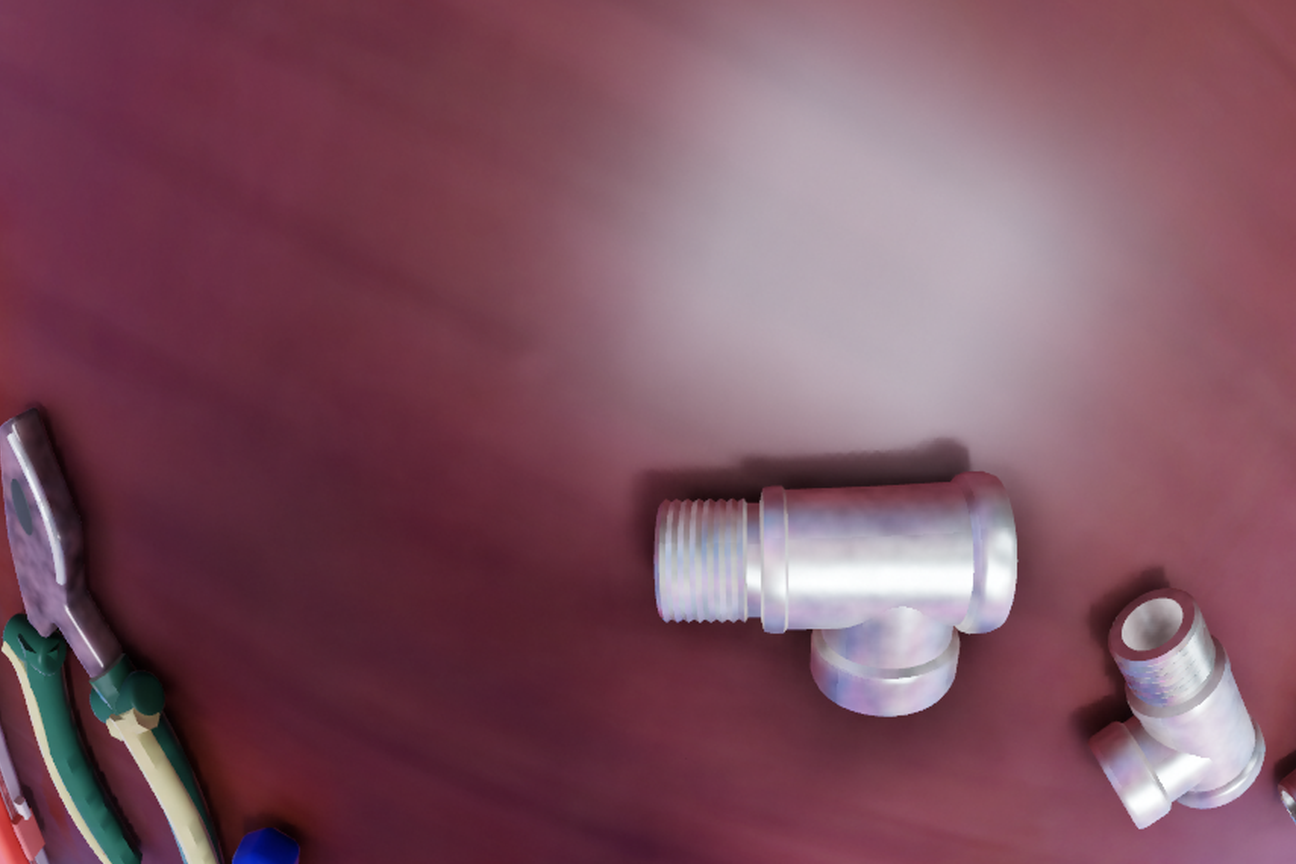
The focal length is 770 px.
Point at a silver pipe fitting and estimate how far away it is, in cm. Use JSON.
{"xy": [845, 576], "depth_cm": 10.6}
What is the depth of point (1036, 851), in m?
0.161
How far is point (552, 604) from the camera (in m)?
0.134
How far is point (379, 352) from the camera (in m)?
0.119
